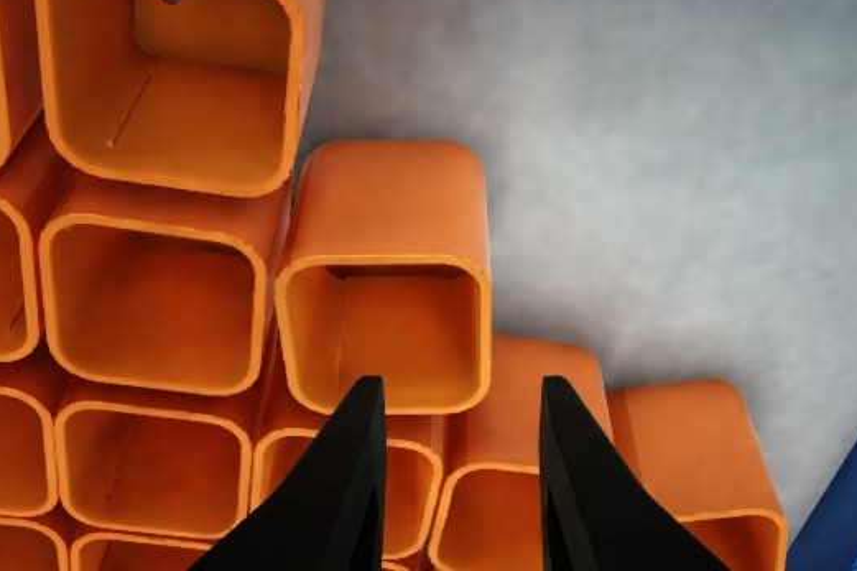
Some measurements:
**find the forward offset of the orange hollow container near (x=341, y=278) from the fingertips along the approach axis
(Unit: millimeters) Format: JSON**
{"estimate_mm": 46}

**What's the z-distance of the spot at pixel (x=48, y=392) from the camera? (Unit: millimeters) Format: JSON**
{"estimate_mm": 158}

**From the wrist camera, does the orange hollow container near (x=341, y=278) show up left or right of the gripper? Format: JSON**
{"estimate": "left"}

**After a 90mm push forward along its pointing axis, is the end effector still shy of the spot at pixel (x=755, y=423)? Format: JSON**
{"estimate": false}

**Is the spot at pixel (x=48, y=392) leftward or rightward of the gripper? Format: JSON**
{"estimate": "left"}

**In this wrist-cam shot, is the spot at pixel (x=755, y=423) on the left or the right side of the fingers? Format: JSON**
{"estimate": "right"}

